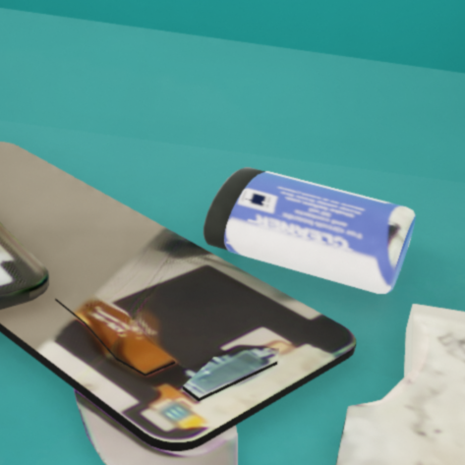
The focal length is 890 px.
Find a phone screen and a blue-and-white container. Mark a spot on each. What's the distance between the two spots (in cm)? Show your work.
Phone screen: at (205, 339), depth: about 21.4 cm
Blue-and-white container: at (339, 228), depth: about 24.7 cm
Offset across the image: about 4.5 cm
Depth offset = 24.7 - 21.4 = 3.3 cm
Straight-line distance = sqrt(offset across the image^2 + depth offset^2) = sqrt(4.5^2 + 3.3^2) = 5.6 cm
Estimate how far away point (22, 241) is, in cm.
24.6
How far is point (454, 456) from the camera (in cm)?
18.1
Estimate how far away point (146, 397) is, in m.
0.190
